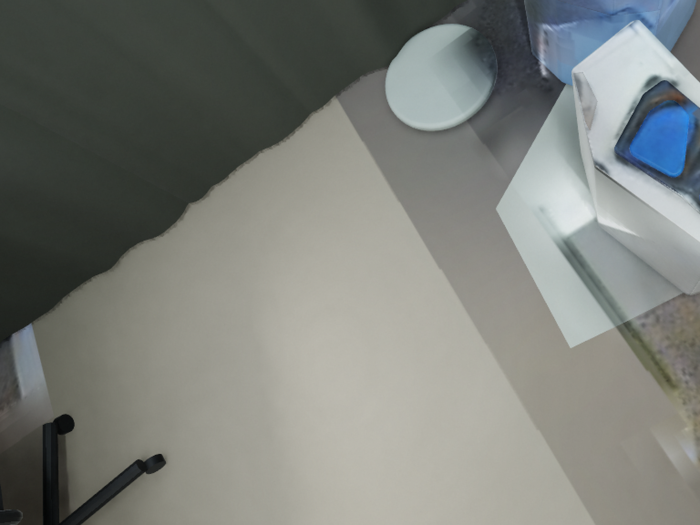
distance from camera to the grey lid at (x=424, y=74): 1.5m.
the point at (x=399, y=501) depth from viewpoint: 1.3m.
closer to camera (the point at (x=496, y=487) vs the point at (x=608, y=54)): The point at (x=608, y=54).
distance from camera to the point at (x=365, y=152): 1.6m.
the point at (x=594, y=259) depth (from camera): 1.3m.
